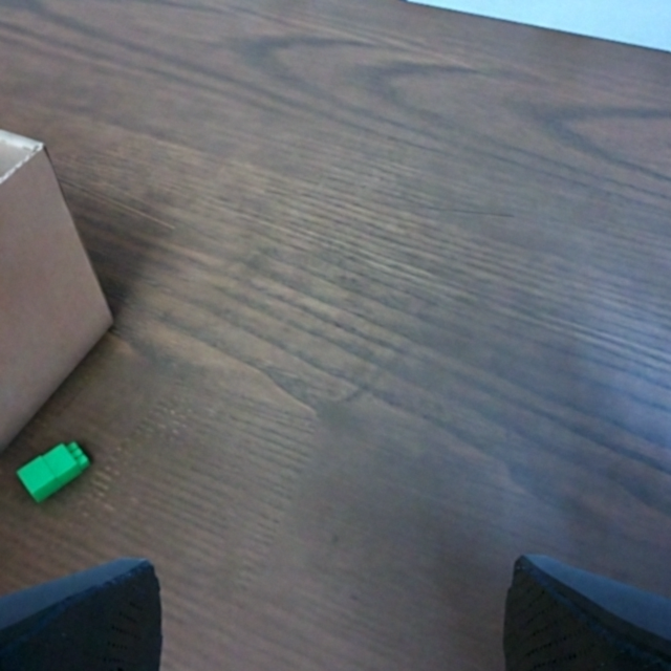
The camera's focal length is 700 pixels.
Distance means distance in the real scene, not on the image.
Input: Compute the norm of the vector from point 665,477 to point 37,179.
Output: 264 millimeters.
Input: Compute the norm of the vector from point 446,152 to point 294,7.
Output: 194 millimeters.
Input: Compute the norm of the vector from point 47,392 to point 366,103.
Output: 259 millimeters.
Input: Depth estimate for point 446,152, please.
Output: 405 millimeters.
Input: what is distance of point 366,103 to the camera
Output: 435 millimeters.
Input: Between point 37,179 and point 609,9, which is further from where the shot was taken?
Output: Point 609,9.
